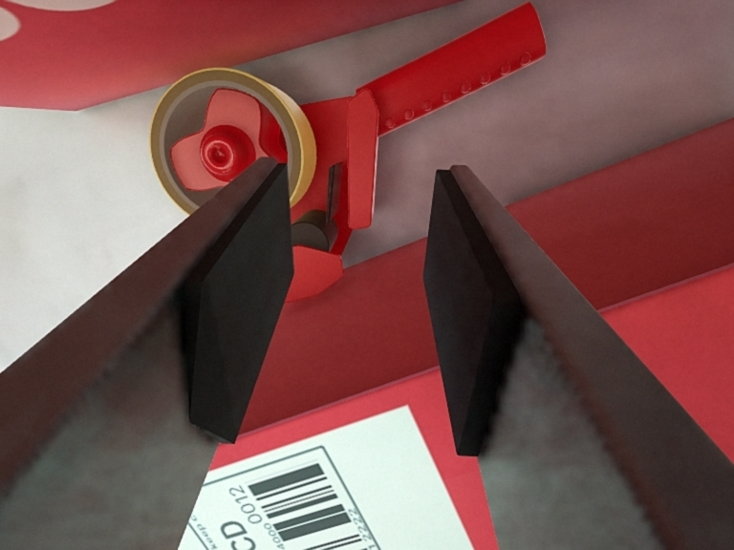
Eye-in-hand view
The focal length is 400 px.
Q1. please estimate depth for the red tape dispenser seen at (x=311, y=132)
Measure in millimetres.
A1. 257

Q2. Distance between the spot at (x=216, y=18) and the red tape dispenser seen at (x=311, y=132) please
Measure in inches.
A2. 3.6

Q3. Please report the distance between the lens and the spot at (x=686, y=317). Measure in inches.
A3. 4.4

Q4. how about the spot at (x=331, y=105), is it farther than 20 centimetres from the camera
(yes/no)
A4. yes

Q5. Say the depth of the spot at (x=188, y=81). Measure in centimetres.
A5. 21.7

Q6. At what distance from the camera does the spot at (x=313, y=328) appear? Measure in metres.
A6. 0.208

